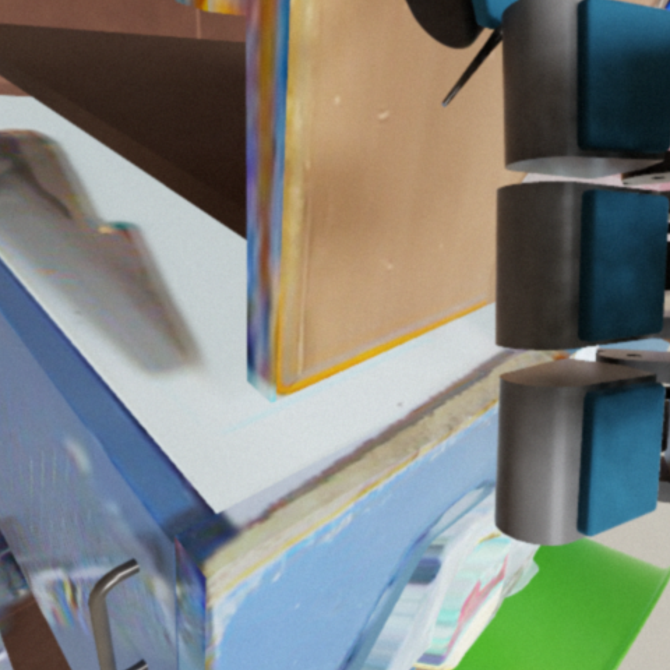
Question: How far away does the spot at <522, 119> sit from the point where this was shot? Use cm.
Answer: Approximately 8.3 centimetres.

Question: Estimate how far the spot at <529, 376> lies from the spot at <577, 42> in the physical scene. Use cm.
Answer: Approximately 5.2 centimetres.

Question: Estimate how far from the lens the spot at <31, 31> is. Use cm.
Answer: Approximately 70.3 centimetres.

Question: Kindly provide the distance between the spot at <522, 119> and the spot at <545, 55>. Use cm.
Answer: Approximately 1.0 centimetres.

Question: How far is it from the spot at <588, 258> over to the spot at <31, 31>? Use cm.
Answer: Approximately 81.8 centimetres.

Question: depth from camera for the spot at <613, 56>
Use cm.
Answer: Approximately 7.9 centimetres.

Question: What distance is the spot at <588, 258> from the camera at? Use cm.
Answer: Approximately 7.3 centimetres.

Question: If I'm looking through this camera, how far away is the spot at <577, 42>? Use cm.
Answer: Approximately 7.9 centimetres.

